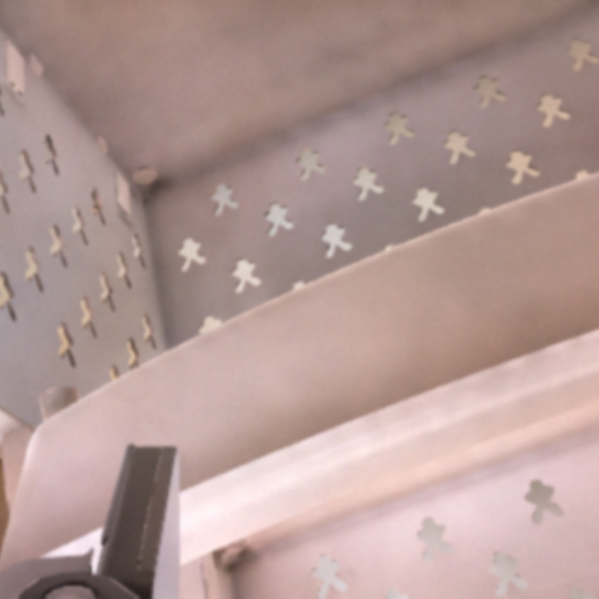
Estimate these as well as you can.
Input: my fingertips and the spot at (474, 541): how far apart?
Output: about 35.7cm
